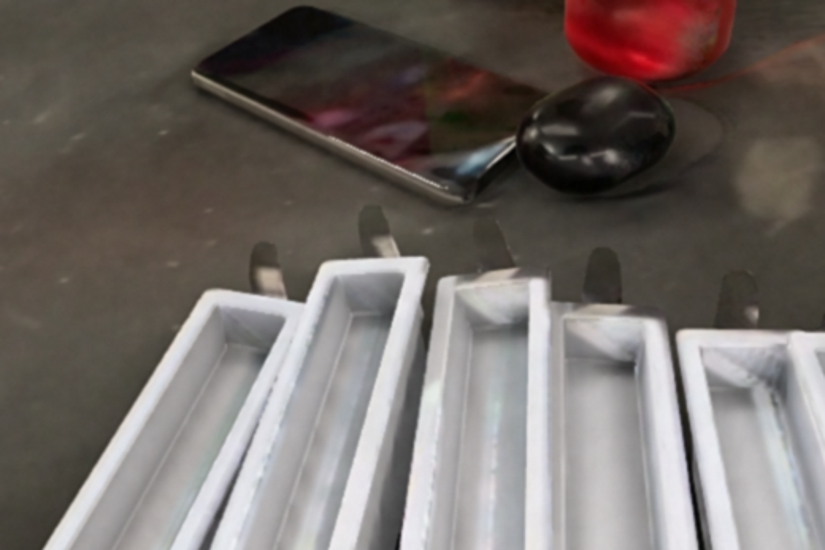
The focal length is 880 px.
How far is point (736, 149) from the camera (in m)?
0.363
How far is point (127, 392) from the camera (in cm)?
28.8
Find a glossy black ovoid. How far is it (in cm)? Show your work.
Position in the image: (610, 118)
Edges: (527, 169), (666, 100)
Size in the image = √((666 - 527)² + (169 - 100)²) = 155 px
Actual size ≈ 6.3 cm
Depth = focal length · actual size / size in the image = 880 · 6.3 / 155 = 35.8 cm
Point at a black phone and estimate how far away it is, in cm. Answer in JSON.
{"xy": [353, 108], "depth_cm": 38.9}
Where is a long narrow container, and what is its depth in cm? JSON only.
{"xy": [491, 387], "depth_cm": 24.7}
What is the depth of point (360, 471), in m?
0.203
